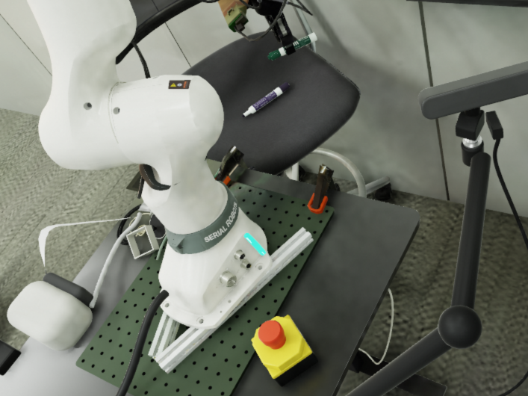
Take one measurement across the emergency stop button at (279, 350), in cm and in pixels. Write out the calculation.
True size: about 7.2 cm
Endpoints: (262, 362), (302, 335)
Apparent size = sqrt((302 - 262)^2 + (362 - 335)^2) = 48 px
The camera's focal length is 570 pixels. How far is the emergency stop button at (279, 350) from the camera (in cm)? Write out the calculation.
Depth = focal length * true size / apparent size = 570 * 7.2 / 48 = 85.5 cm
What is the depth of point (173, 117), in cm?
71.0
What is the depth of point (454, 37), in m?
1.437
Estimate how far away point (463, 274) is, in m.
0.643
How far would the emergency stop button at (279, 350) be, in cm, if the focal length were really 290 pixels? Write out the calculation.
Depth = focal length * true size / apparent size = 290 * 7.2 / 48 = 43.5 cm
